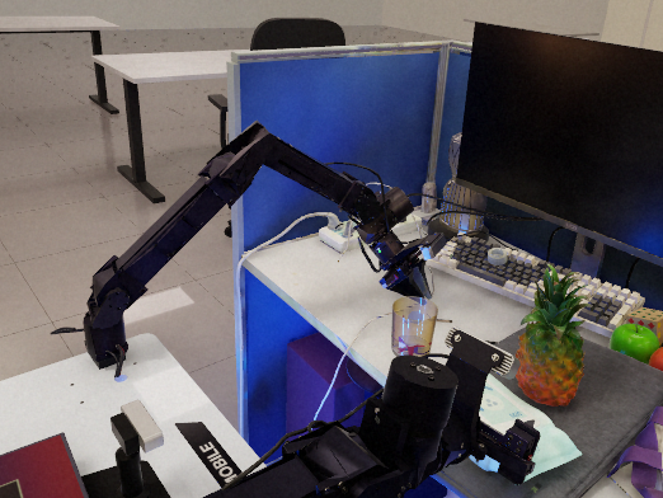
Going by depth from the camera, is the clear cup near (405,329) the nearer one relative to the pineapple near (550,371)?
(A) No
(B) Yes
(A)
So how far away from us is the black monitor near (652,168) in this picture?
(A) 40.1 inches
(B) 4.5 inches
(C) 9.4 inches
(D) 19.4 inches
(A)
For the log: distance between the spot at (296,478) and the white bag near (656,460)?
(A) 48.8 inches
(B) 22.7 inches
(B)
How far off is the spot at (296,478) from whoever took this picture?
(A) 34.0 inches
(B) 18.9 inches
(B)
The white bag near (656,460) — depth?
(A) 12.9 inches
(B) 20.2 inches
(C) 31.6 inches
(C)
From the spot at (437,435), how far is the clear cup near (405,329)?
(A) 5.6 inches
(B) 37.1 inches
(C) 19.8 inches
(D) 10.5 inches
(C)
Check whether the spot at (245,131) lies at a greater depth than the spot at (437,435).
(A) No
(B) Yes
(B)
